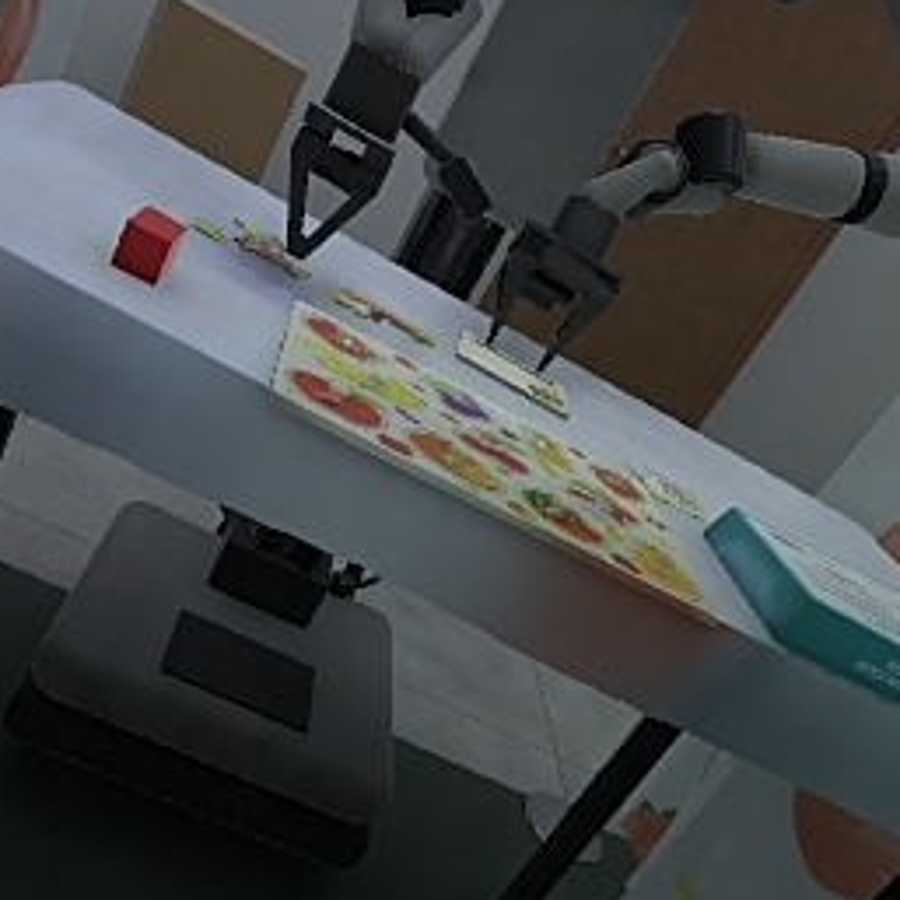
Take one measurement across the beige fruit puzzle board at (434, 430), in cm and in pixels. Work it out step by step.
Real span ≈ 28.4 cm
Endpoints: (280, 348), (693, 568)
Span in the image = √((693 − 280)² + (568 − 348)²) = 468 px
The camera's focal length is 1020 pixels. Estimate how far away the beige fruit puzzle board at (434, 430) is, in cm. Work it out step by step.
Distance from the camera = focal length × real span / span in the image = 1020 × 28.4 / 468 = 61.9 cm
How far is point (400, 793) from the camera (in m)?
1.627
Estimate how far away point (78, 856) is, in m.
1.203
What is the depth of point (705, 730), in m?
0.638
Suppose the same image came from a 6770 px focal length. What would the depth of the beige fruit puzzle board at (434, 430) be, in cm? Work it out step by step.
Distance from the camera = focal length × real span / span in the image = 6770 × 28.4 / 468 = 410.8 cm
